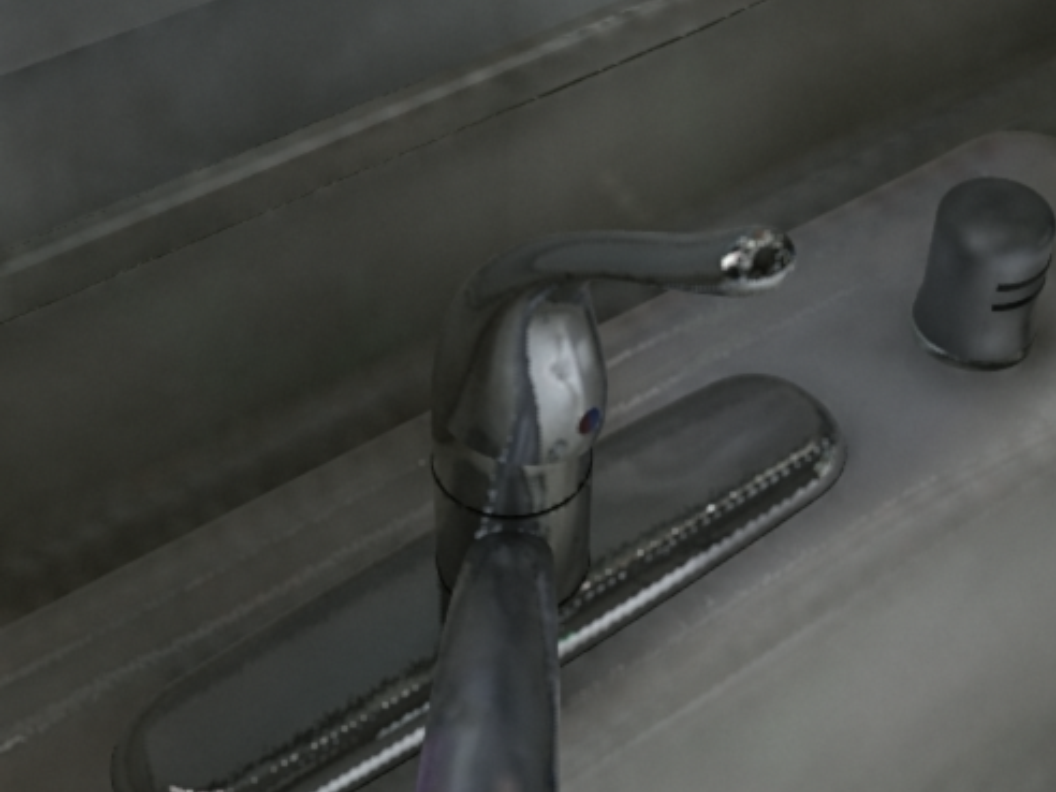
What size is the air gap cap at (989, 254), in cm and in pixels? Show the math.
True size: about 6.7 cm
Edges: (961, 368), (1008, 180)
Apparent size = sqrt((1008 - 961)^2 + (368 - 180)^2) = 194 px
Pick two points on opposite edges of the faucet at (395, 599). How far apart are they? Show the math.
True size: about 23.9 cm
Edges: (111, 780), (750, 373)
Apparent size = sqrt((750 - 111)^2 + (780 - 373)^2) = 758 px
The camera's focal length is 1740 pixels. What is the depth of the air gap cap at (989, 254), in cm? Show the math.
Distance = focal length * true size / apparent size = 1740 * 6.7 / 194 = 60.1 cm
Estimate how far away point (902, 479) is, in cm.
57.6
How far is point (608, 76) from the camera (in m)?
0.582
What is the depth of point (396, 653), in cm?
49.7
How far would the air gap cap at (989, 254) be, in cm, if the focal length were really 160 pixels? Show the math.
Distance = focal length * true size / apparent size = 160 * 6.7 / 194 = 5.5 cm
